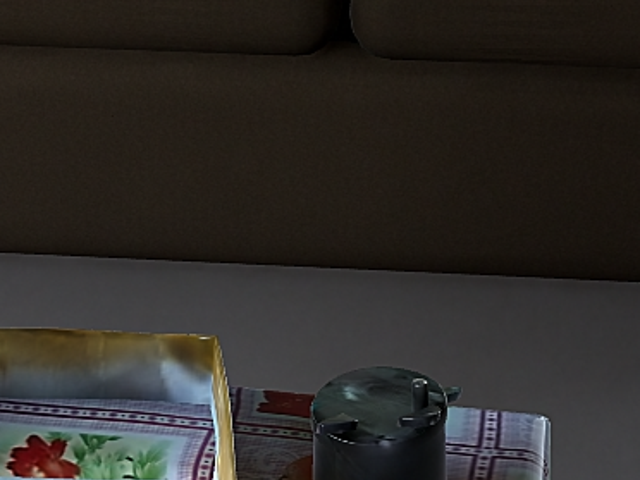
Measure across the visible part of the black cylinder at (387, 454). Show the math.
Actual size ≈ 6.1 cm
Opposite edges: (313, 445), (445, 462)
Apparent size = sqrt((445 - 313)^2 + (462 - 445)^2) = 133 px
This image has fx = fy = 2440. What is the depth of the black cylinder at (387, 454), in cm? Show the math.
Distance from the camera = focal length * actual size / apparent size = 2440 * 6.1 / 133 = 111.9 cm
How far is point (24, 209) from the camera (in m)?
2.92
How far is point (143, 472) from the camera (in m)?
1.17
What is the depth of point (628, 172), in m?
2.80
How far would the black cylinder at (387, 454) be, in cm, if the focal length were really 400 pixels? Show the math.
Distance from the camera = focal length * actual size / apparent size = 400 * 6.1 / 133 = 18.3 cm
